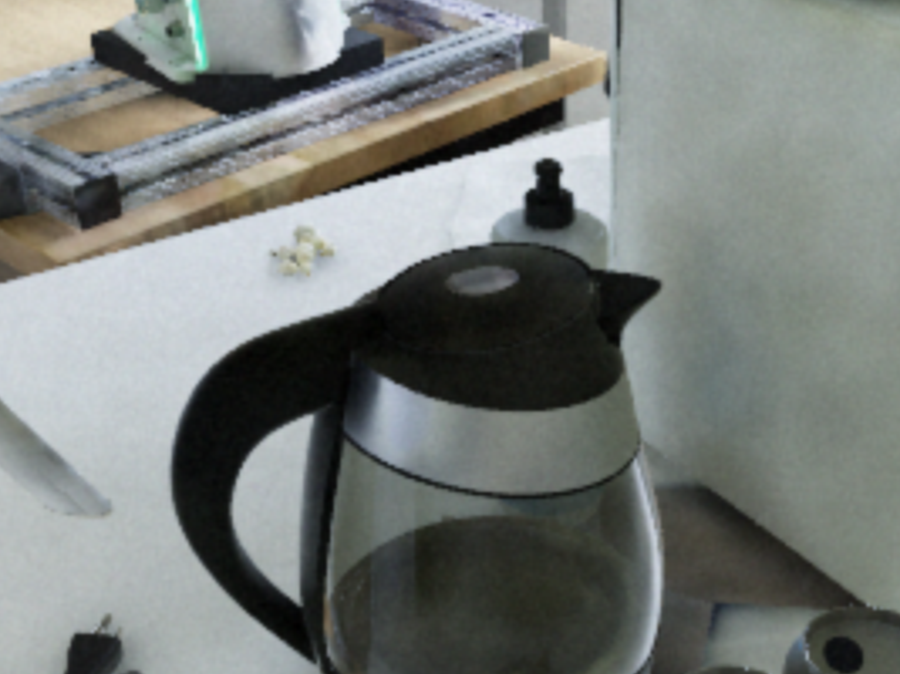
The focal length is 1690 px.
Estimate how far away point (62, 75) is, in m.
1.487
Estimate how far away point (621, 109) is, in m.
0.921
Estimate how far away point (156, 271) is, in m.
1.237
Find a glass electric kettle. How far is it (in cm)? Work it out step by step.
Location: (433, 500)
Opposite edges: (175, 514), (656, 508)
Size in the image = sqrt((656 - 175)^2 + (514 - 508)^2) = 481 px
Real size ≈ 21.1 cm
Distance from the camera = focal length * real size / size in the image = 1690 * 21.1 / 481 = 74.1 cm
